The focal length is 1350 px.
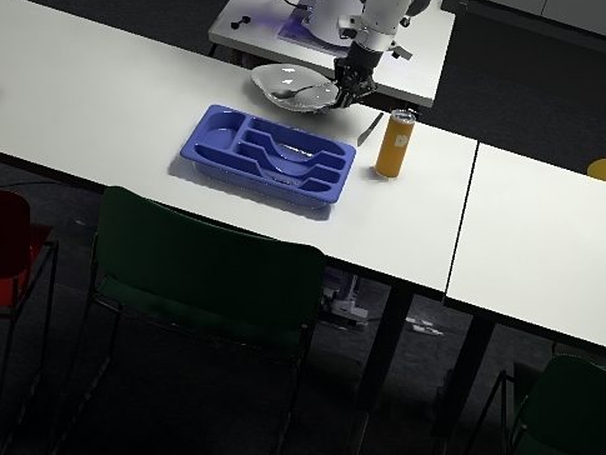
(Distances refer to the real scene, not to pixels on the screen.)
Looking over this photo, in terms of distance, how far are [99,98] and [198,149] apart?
1.033 ft

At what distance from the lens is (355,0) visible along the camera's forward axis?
3468 mm

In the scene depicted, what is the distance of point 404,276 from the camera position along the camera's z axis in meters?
2.71

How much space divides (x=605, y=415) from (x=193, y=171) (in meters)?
0.99

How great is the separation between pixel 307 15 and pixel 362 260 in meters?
1.16

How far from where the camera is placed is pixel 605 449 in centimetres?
266.0

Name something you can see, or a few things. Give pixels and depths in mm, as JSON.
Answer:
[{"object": "green chair", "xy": [153, 269], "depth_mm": 2778}, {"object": "orange drink can", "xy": [395, 159], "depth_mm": 3024}, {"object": "blue cutlery tray", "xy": [250, 149], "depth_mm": 2935}]

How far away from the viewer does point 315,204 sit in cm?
284.6

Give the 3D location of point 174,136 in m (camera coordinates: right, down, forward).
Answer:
(-0.283, -0.199, 2.978)

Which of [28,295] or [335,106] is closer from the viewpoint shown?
[28,295]

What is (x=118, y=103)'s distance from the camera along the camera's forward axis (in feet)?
10.01

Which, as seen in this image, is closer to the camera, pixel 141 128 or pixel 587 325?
pixel 587 325

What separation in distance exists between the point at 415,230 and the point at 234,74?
717 mm

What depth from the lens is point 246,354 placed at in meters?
2.92

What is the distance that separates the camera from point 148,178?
2.80 meters

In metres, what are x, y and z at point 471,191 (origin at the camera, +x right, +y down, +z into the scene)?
(0.387, -0.082, 3.092)

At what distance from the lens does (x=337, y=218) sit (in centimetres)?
284.4

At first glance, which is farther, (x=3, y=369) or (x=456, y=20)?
(x=456, y=20)
